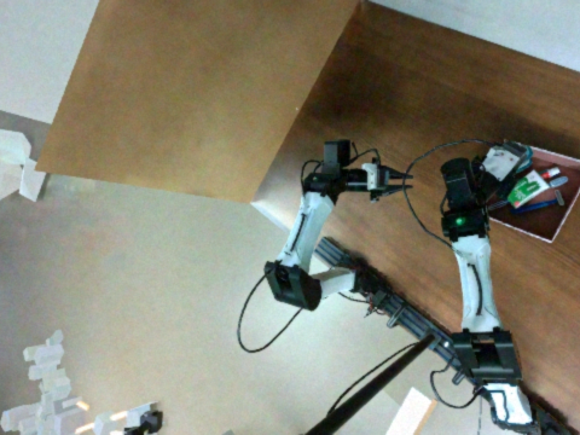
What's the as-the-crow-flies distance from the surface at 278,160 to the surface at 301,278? 73 centimetres
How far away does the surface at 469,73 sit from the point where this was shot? 105 centimetres
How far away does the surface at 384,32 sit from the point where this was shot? 121 centimetres
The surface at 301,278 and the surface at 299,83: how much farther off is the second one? 53 centimetres
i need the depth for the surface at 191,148 110 centimetres
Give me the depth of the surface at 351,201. 122 centimetres
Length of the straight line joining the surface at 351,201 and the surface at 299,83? 44 centimetres
